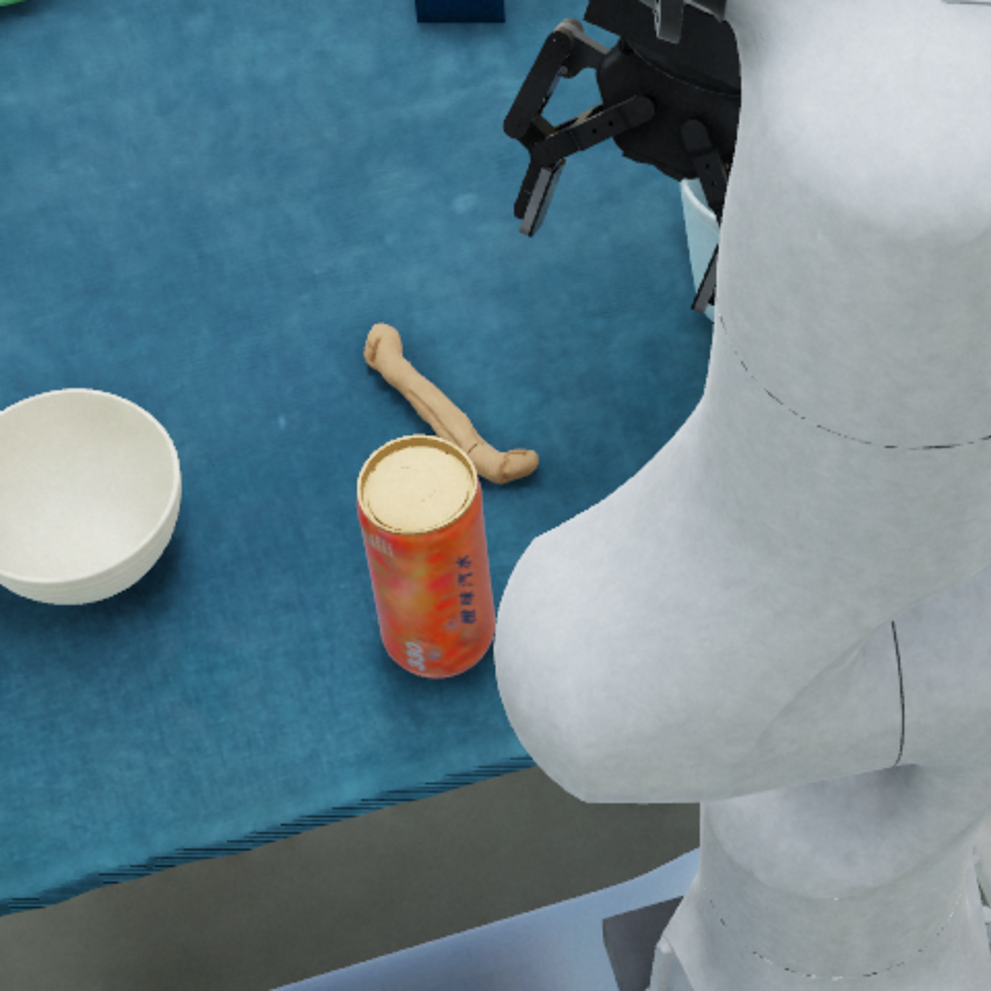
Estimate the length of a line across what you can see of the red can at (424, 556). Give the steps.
True span ~ 5.7 cm
Edges: (367, 563), (487, 550)
Apparent span = sqrt((487 - 367)**2 + (563 - 550)**2) = 121 px
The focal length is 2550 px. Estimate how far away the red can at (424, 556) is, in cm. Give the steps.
Distance = focal length * true span / apparent span = 2550 * 5.7 / 121 = 120.1 cm
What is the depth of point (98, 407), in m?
1.32
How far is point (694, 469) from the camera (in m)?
0.80
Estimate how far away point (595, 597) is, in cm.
83.6
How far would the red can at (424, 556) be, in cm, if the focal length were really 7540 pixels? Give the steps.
Distance = focal length * true span / apparent span = 7540 * 5.7 / 121 = 355.2 cm
